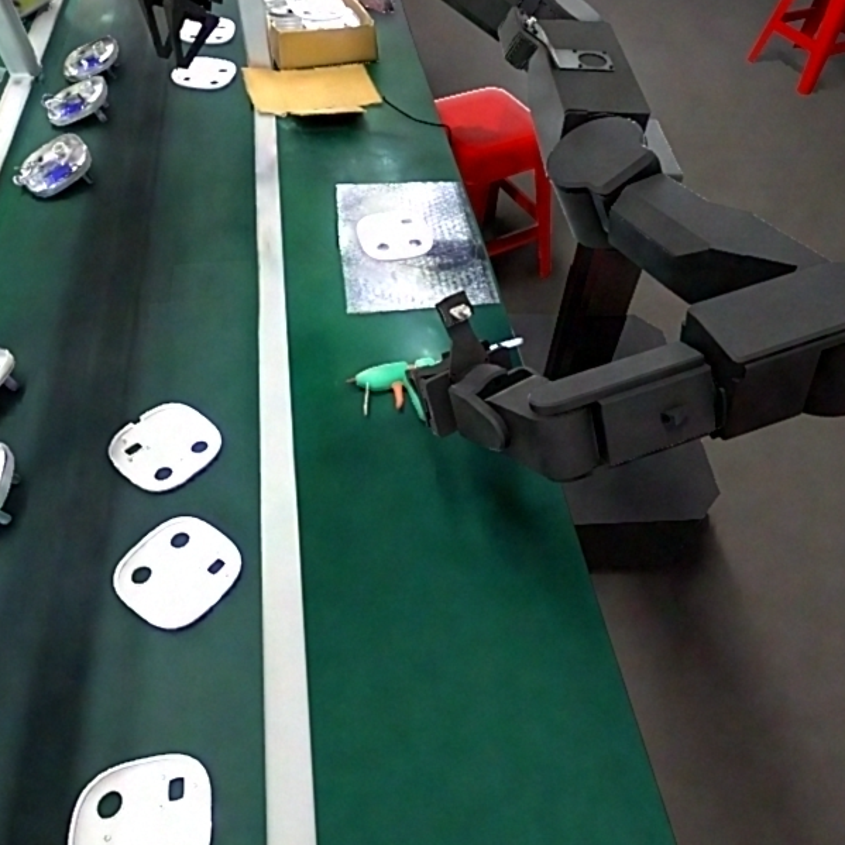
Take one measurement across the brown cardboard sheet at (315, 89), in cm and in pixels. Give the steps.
Real size ≈ 24.4 cm
Edges: (247, 92), (376, 88)
Size in pixels = sqrt((376 - 247)^2 + (92 - 88)^2) = 129 px
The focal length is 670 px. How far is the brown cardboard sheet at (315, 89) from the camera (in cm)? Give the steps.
Distance from the camera = focal length * real size / size in pixels = 670 * 24.4 / 129 = 126.7 cm
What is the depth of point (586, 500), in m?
1.382
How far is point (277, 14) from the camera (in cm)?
137.7
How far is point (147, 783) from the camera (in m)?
0.587
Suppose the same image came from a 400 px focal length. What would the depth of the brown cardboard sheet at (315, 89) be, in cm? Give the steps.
Distance from the camera = focal length * real size / size in pixels = 400 * 24.4 / 129 = 75.7 cm
